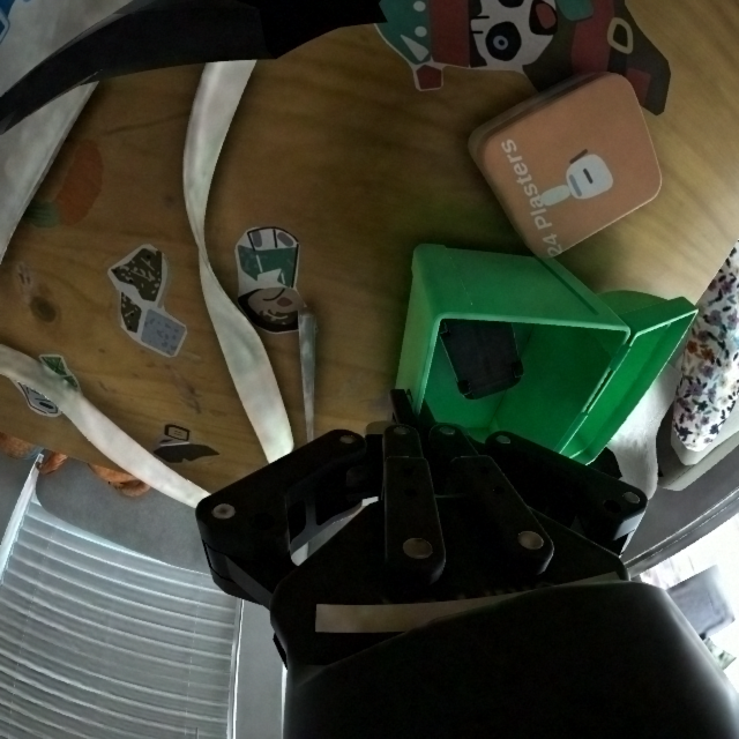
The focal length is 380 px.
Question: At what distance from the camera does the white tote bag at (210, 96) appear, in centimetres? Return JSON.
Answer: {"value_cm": 9.9}

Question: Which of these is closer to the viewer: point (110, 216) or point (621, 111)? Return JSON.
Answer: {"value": "point (621, 111)"}

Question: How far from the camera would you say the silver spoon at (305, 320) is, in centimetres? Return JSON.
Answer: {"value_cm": 17.9}

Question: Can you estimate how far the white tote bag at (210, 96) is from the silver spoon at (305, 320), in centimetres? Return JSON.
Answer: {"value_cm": 10.9}

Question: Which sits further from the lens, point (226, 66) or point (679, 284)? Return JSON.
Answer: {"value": "point (679, 284)"}

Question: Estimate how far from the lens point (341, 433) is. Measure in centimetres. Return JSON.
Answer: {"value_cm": 12.0}

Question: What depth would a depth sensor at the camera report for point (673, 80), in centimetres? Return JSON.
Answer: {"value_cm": 9.7}

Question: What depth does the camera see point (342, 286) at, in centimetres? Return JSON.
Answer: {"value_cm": 17.8}

